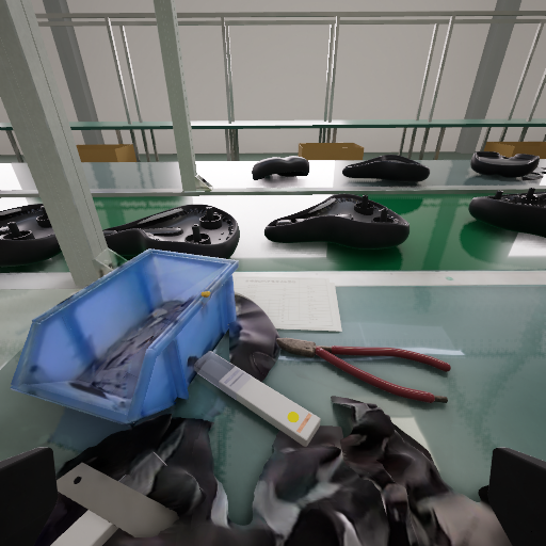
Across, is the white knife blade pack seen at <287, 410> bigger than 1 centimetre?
yes
